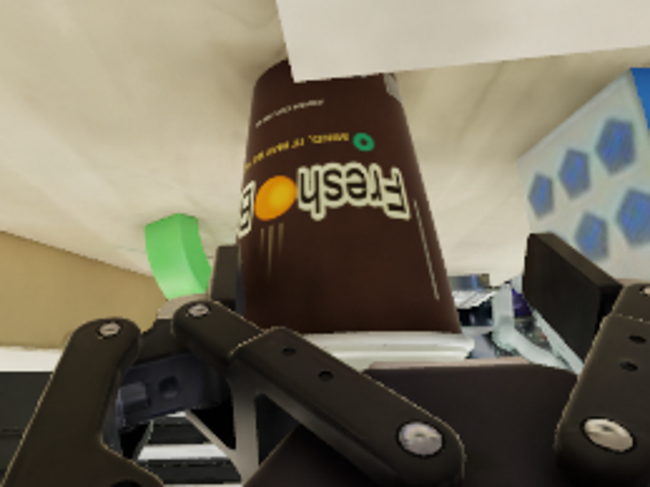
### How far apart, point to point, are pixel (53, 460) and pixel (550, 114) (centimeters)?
24.6

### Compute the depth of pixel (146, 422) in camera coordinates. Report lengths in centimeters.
11.3

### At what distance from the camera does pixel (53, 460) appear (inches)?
2.9

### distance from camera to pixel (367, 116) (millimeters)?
179

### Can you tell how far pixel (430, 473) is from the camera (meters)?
0.070

